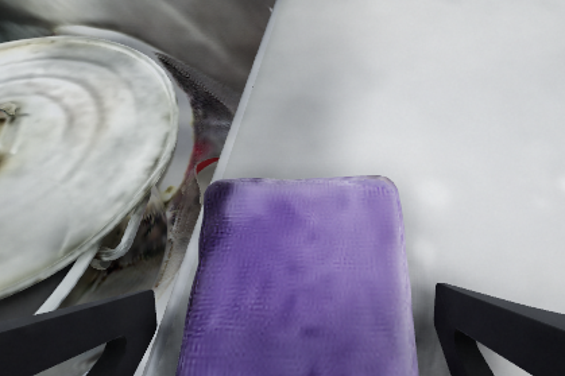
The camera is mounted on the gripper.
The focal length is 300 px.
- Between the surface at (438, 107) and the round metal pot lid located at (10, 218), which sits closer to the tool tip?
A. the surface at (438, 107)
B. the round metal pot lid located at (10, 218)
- A.
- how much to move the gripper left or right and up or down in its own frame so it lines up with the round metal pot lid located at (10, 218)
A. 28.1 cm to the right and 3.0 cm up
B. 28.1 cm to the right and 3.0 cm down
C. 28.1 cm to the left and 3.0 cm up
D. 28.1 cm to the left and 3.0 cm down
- D.
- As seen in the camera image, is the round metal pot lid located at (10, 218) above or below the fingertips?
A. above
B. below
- A.
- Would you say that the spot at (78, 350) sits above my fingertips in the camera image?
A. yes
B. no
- B.
